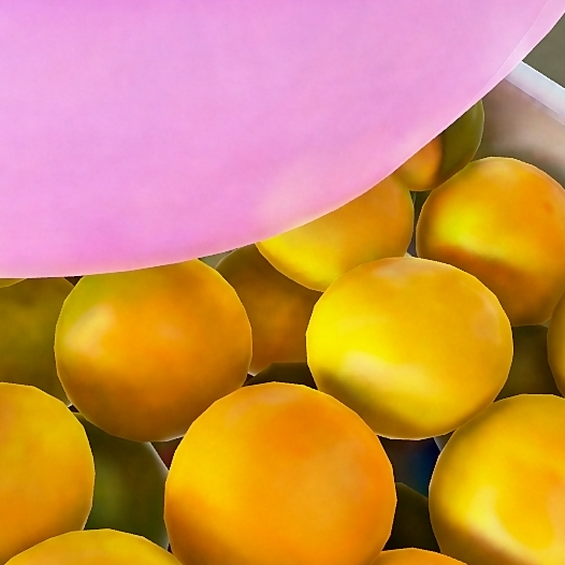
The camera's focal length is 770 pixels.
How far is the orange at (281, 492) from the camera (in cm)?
19.9
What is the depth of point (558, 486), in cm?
20.6
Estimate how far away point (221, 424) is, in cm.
19.9
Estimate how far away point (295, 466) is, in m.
0.19
